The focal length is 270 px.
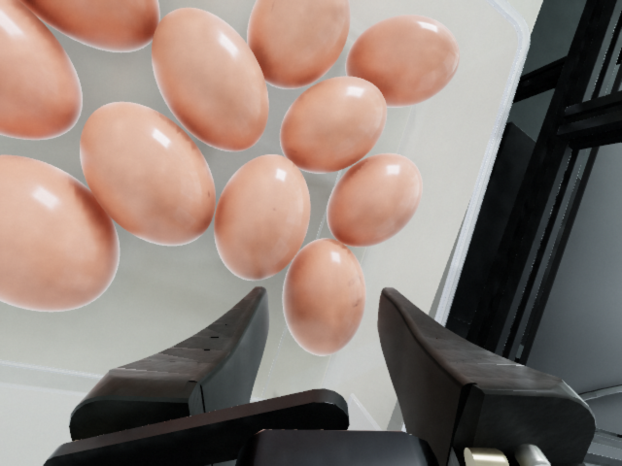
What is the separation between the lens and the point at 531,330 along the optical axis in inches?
10.16

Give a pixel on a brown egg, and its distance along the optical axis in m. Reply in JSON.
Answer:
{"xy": [314, 290], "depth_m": 0.119}

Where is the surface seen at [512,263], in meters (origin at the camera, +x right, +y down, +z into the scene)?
(0.197, 0.030, 0.267)

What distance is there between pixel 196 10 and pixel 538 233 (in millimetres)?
310

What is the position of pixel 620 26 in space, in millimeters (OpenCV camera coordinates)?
(315, -210, 279)

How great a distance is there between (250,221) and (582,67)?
0.381m

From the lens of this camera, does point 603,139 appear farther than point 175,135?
Yes

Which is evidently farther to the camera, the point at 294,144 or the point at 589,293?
the point at 589,293

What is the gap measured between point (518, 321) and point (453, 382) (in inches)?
10.47

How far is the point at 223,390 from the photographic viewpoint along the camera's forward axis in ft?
0.218

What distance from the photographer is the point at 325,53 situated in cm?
12.1

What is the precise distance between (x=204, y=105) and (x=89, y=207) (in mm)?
55

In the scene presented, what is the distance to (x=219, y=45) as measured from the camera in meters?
0.099

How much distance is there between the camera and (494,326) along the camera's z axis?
25.5 cm

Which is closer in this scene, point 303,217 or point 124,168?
point 124,168

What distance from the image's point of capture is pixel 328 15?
0.372 ft

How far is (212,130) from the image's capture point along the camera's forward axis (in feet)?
0.354

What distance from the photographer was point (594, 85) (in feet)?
0.883
